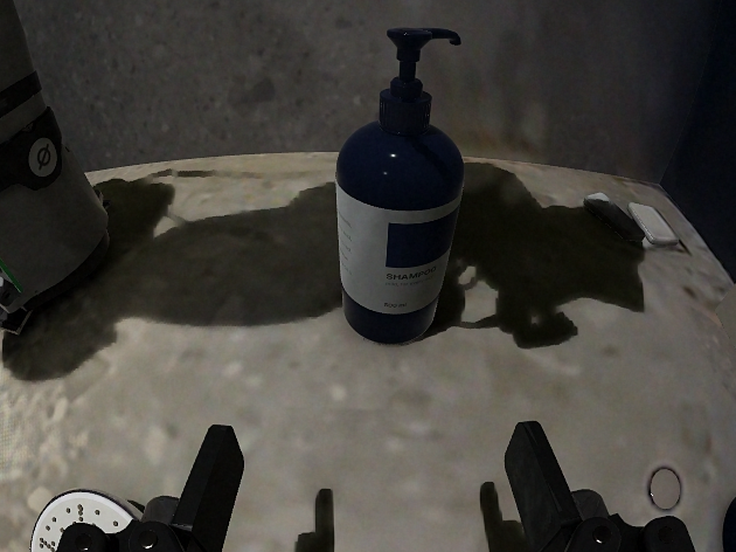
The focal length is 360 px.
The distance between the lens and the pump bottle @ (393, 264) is 199 millimetres.
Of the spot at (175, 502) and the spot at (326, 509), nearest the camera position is the spot at (175, 502).
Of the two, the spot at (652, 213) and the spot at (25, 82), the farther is the spot at (652, 213).
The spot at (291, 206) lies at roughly 376 millimetres from the camera.
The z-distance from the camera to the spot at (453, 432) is 213 millimetres.
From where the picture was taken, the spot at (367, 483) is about 191 millimetres away.
